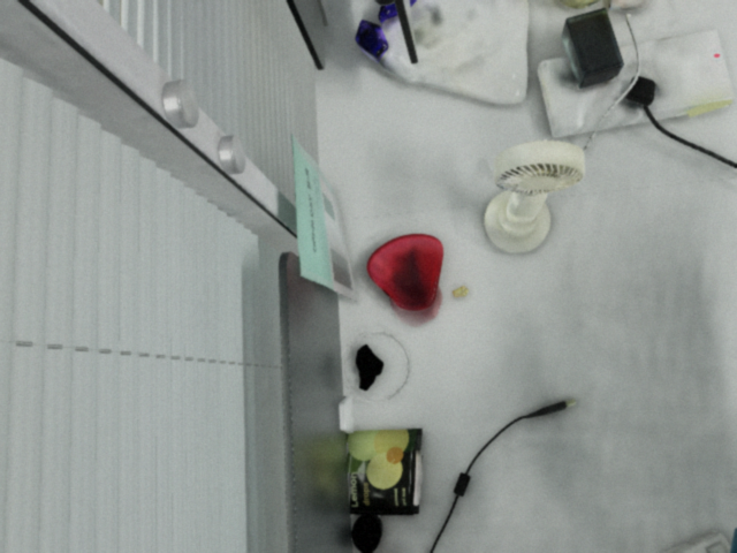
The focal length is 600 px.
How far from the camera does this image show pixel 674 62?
757 millimetres

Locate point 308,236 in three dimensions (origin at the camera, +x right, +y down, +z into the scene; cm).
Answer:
(-6.4, -4.2, 63.5)

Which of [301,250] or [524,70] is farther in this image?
[524,70]

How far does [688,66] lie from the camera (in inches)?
29.67

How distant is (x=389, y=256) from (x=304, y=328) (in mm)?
213

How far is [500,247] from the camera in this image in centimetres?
76.9

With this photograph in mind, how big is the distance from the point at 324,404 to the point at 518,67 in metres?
0.504

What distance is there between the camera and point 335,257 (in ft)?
2.422

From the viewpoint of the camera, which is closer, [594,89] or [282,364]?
[282,364]

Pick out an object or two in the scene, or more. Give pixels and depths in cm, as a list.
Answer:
- red box (416, 292): 75.7 cm
- black power adapter (592, 45): 73.4 cm
- white desk fan (542, 167): 59.7 cm

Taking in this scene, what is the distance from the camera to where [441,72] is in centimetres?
80.6

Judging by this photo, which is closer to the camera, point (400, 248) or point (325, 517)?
point (325, 517)

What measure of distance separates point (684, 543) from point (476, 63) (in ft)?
2.083

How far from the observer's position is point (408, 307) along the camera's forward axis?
753 mm

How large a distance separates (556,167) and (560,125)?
190 mm

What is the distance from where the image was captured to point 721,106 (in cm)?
74.0

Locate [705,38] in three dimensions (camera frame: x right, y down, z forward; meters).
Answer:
(0.425, -0.300, 0.757)

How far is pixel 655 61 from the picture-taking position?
761 millimetres
